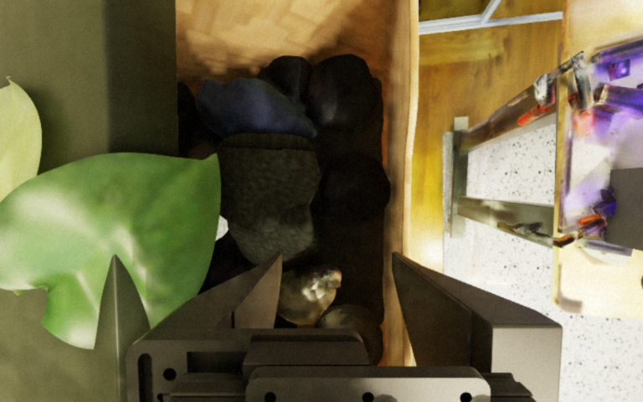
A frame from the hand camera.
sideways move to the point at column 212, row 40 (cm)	11 to the left
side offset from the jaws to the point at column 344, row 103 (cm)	1 to the right
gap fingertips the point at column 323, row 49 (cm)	20
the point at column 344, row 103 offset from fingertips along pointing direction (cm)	6
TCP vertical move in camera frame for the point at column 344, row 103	up
